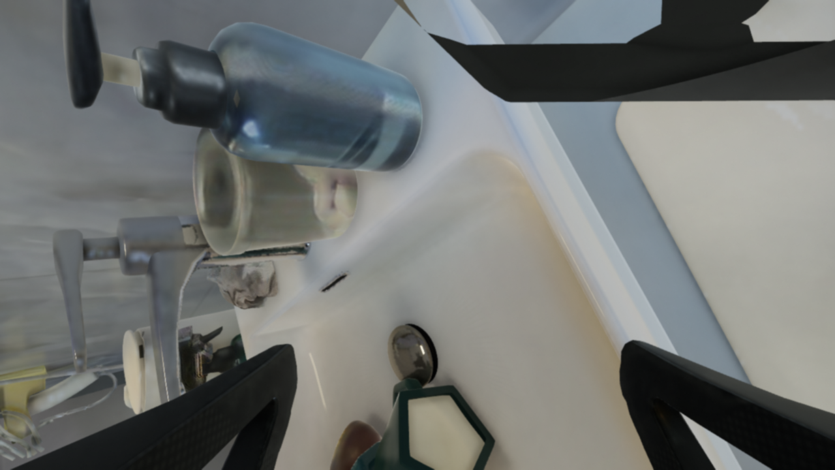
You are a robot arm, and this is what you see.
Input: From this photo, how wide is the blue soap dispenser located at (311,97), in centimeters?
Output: The blue soap dispenser located at (311,97): about 6.2 centimeters.
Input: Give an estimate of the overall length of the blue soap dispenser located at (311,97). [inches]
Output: My estimate is 4.3 inches.
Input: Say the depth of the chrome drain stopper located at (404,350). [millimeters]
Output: Around 370 millimeters.
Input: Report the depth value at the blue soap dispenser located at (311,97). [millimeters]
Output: I'd say 170 millimeters.
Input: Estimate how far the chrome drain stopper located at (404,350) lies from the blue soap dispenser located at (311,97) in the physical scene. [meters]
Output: ~0.276 meters
